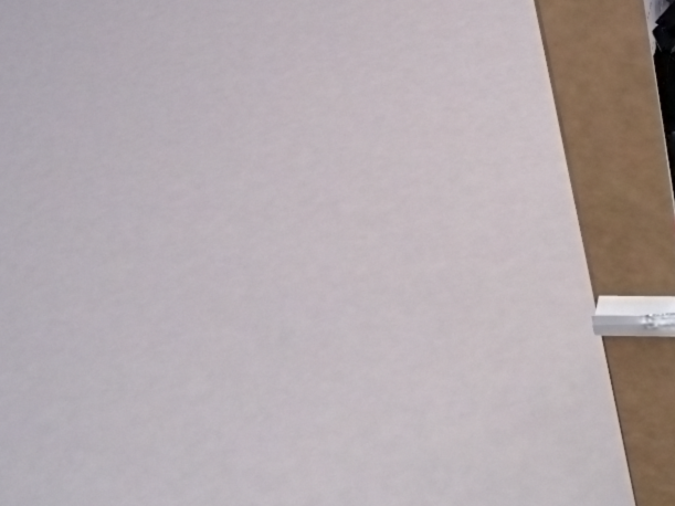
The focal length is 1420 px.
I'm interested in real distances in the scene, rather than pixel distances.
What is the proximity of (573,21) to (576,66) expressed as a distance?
1.57 inches

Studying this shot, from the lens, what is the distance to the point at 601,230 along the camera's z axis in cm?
116.0

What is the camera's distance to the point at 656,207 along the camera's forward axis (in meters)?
1.127

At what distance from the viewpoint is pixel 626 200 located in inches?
44.56

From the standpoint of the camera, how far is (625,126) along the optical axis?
1.084 metres

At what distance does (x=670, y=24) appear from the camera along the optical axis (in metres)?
1.113

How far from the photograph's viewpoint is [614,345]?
1.223m

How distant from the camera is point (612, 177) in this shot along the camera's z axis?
44.09 inches

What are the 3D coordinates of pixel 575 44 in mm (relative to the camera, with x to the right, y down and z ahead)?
(176, -154, 1045)

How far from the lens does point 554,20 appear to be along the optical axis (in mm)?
1036

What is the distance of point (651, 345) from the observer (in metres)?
1.211

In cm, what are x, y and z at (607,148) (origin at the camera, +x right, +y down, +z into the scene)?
(21.1, -8.1, 110.3)

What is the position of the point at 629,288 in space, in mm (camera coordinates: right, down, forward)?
(246, 30, 1193)
